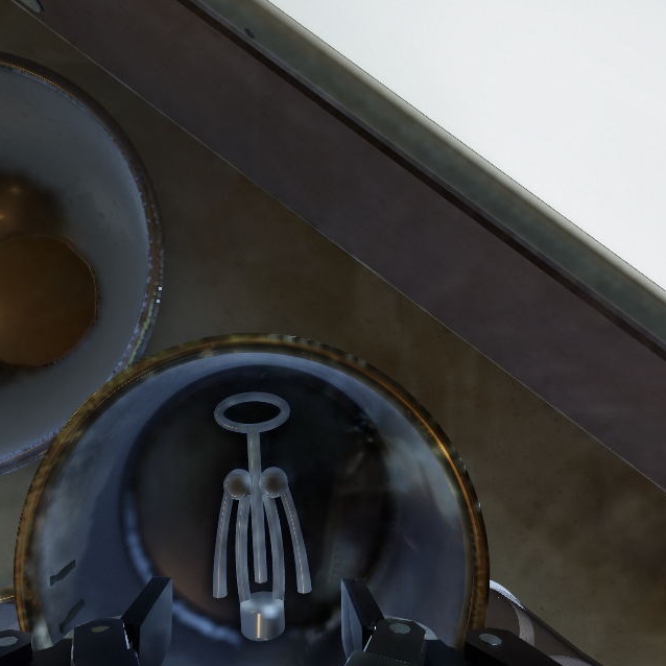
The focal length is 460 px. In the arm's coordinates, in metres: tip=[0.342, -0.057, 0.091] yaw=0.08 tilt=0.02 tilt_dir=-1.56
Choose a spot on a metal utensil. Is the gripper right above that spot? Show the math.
Metal utensil: pixel (257, 609)
Spot straight below the gripper: (267, 523)
Error right in the picture ≈ -0.004 m
Error up in the picture ≈ -0.039 m
Picture right, in the arm's axes = (cos(yaw), sin(yaw)) = (cos(0.08), sin(0.08)) = (0.997, 0.080)
Picture up, in the arm's axes = (-sin(yaw), cos(yaw)) = (-0.080, 0.997)
Move = error right · picture right + error up · picture up = -0.004 · (0.997, 0.080) + (-0.039) · (-0.080, 0.997) = (-0.001, -0.039) m
Target = tip + move = (0.342, -0.057) + (-0.001, -0.039) = (0.341, -0.096) m
Length of the move = √((-0.001)² + (-0.039)²) = 0.039 m
Lined up (within 0.02 m)? 0.039 ≥ 0.02, so no
